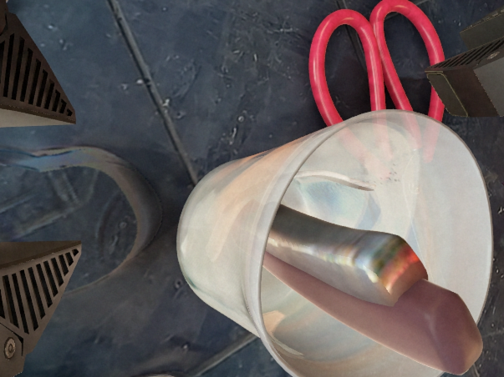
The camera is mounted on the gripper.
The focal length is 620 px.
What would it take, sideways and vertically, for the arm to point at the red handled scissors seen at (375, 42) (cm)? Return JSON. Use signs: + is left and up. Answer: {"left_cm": -12.4, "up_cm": 7.9}
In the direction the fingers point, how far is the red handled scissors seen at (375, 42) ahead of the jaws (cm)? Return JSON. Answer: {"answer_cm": 17.5}
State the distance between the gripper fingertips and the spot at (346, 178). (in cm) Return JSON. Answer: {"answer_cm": 14.0}
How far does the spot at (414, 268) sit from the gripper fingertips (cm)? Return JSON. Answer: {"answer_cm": 13.4}
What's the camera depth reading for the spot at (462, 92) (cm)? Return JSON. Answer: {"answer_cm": 28.8}
